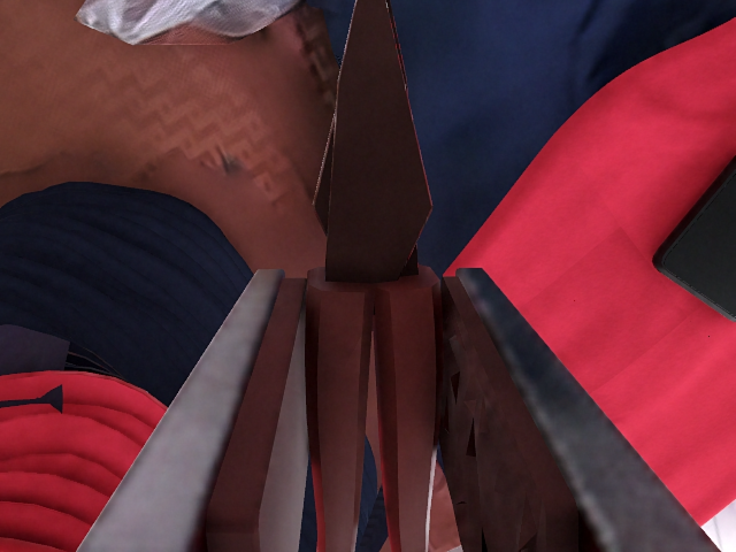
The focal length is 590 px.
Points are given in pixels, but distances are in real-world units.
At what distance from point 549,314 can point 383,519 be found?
0.483ft

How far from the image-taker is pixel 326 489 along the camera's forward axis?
7.0 centimetres

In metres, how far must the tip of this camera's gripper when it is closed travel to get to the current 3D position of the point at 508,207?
0.26

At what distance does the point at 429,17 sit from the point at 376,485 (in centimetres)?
34.7

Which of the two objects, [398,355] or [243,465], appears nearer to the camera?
[243,465]

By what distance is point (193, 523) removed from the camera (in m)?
0.03

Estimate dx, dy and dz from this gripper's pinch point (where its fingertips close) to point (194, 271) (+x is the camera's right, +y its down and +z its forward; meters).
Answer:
(-0.112, -0.012, 0.300)

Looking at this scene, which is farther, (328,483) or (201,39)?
(201,39)

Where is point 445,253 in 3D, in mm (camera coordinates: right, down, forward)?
(49, -14, 370)

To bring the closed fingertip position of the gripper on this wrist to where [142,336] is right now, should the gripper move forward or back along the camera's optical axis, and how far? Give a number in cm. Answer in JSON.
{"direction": "forward", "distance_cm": 25.3}

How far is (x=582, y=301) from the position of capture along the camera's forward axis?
0.33m

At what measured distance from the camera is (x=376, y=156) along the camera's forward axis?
0.06 meters

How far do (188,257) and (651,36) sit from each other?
0.30 m

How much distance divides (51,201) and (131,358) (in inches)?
5.04

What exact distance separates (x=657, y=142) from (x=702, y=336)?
0.12 meters

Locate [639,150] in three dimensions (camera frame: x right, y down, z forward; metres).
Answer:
(0.145, -0.067, 0.314)

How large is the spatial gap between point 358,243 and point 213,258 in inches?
13.40

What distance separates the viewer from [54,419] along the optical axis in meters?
0.21

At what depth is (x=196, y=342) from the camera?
0.36 meters

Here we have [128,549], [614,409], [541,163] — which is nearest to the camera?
[128,549]

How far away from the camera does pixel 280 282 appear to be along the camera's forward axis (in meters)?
0.07

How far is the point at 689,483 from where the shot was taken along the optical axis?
1.215 feet

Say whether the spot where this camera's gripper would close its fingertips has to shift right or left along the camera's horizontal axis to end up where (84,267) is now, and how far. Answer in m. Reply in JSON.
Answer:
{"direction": "left", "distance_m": 0.162}

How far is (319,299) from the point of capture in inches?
2.54

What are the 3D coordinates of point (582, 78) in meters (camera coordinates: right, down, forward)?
(0.124, -0.114, 0.339)

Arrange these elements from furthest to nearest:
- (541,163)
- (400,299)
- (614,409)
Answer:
(614,409)
(541,163)
(400,299)

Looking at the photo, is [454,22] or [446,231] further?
[446,231]
